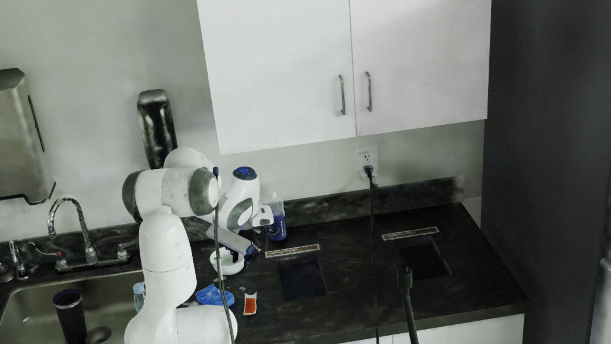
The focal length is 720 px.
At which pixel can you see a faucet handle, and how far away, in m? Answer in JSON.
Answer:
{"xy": [32, 247], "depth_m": 2.390}

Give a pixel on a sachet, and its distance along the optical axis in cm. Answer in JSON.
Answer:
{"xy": [249, 300], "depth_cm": 218.2}

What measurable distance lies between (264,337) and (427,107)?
803 millimetres

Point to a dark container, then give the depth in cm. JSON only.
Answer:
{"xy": [70, 304], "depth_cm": 223.1}

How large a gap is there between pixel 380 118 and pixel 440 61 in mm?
232

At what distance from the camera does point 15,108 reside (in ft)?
6.703

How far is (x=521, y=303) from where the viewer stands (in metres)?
2.078

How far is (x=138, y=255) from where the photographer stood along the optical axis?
246.6 cm

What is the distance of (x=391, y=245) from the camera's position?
2.398 metres

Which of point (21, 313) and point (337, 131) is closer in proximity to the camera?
point (337, 131)

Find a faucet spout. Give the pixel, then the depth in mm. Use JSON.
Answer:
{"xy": [79, 206], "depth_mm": 2320}

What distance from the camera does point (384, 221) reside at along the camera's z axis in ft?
8.306

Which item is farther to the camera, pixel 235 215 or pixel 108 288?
pixel 108 288

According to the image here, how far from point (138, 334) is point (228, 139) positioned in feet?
2.096

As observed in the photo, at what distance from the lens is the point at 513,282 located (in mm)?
2167

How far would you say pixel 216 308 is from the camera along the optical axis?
1.643 metres

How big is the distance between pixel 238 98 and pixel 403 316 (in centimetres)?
77.7

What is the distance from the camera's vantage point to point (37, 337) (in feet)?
7.707

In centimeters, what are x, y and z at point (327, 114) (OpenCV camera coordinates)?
(6.3, -16.3, 203.6)

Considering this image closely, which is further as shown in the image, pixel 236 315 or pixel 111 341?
pixel 111 341

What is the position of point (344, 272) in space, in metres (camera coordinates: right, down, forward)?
(0.124, 0.317, 2.284)
